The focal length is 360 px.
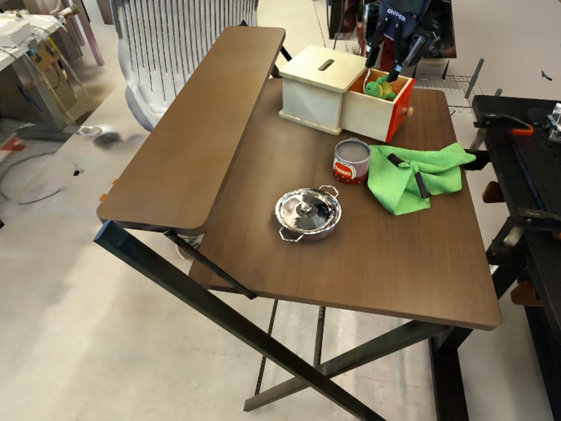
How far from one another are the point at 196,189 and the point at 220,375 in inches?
32.71

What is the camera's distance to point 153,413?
1044 mm

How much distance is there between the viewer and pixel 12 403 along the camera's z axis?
1.062 meters

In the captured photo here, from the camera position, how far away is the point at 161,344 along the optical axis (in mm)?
1180

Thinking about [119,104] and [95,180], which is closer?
[95,180]

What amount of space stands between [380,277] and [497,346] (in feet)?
3.017

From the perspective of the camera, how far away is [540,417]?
3.382ft

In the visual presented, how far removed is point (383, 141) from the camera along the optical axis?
2.485ft

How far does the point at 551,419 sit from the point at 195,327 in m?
1.107

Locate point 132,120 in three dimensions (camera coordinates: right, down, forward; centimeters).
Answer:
(-84.1, -51.0, 205.8)

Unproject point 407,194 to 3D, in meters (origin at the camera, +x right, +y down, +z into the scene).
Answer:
(0.231, -0.030, 0.648)

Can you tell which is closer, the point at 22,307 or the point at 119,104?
the point at 22,307

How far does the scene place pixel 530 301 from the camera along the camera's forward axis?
65.2 centimetres

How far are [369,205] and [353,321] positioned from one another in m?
0.722

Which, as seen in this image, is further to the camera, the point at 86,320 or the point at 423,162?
the point at 86,320

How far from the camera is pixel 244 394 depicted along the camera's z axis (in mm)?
1077

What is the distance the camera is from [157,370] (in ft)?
3.692

